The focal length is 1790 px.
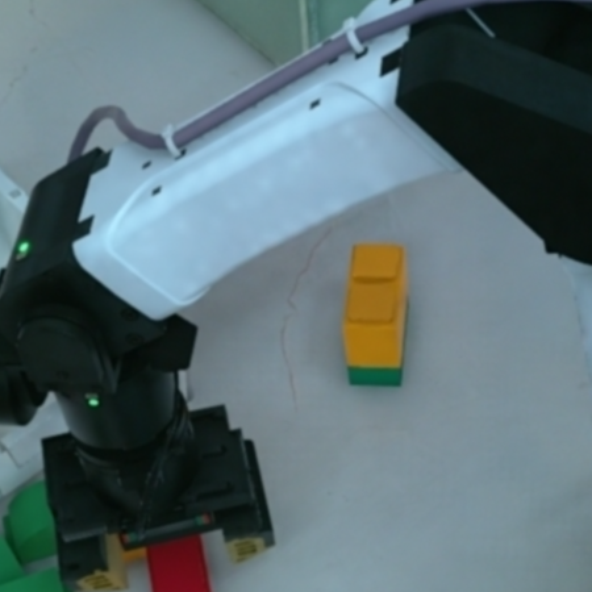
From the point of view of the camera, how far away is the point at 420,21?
65.8cm

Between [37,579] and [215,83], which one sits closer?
[37,579]

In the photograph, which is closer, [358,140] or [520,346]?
[358,140]

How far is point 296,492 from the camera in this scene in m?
1.056

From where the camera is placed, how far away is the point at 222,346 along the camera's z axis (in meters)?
1.131

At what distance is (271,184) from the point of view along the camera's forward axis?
69.8cm

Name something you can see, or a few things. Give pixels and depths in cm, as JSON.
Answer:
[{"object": "large red toy brick", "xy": [190, 578], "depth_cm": 99.9}, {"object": "yellow-orange toy brick", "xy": [375, 311], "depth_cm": 105.5}]

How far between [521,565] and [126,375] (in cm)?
30.4

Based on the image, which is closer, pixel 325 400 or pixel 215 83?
pixel 325 400

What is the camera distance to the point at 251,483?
91.4 centimetres

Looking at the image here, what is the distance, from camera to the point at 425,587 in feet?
3.304

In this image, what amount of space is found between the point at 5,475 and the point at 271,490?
0.506 feet

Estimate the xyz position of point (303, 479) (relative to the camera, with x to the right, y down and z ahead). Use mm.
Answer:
(4, 108, 1061)

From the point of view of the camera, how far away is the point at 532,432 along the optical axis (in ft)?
3.495

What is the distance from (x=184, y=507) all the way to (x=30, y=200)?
187 mm

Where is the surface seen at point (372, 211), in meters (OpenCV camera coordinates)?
(0.051, -0.056, 1.189)

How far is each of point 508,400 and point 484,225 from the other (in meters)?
0.141

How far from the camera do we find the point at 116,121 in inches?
30.63
